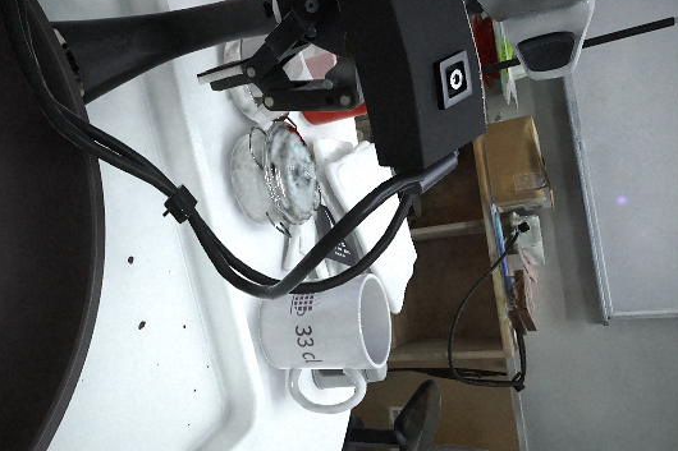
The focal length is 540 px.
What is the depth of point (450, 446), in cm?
120.2
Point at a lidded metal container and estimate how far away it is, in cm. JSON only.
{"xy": [246, 179], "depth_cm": 46.6}
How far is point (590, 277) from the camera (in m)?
1.566
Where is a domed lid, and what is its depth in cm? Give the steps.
Pixel: (283, 142)
Endpoints: (279, 123), (304, 223)
Span in pixels = sqrt((304 - 279)**2 + (223 - 123)**2) = 103 px
Real span ~ 9.4 cm
Distance from the camera = focal length * real span / span in pixels = 540 * 9.4 / 103 = 49.3 cm
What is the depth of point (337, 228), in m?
0.179
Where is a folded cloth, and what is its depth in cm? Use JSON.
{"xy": [349, 182], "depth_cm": 57.1}
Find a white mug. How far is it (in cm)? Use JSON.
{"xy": [315, 343], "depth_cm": 45.4}
